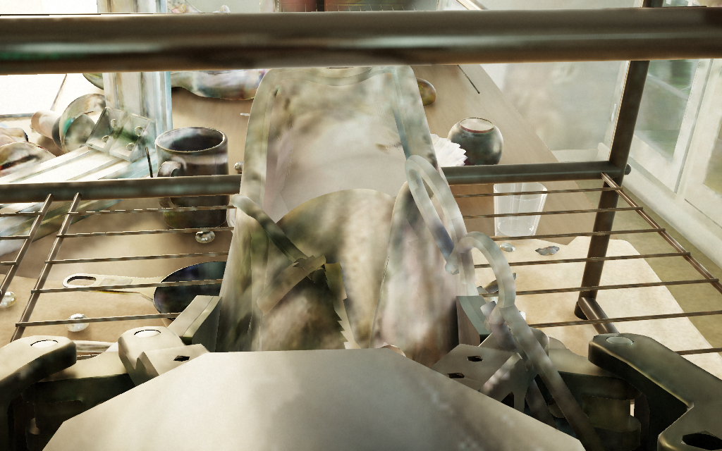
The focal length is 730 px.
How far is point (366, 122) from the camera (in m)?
0.275
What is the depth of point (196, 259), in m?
0.692
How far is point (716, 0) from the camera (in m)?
0.233
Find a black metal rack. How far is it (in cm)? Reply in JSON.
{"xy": [437, 39], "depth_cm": 18.9}
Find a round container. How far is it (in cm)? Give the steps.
Pixel: (482, 125)
Endpoints: (459, 125), (493, 125)
Size in pixels = 493 - 459 = 34 px
Physical size ≈ 4.1 cm
Depth = focal length * physical size / size in pixels = 730 * 4.1 / 34 = 88.0 cm
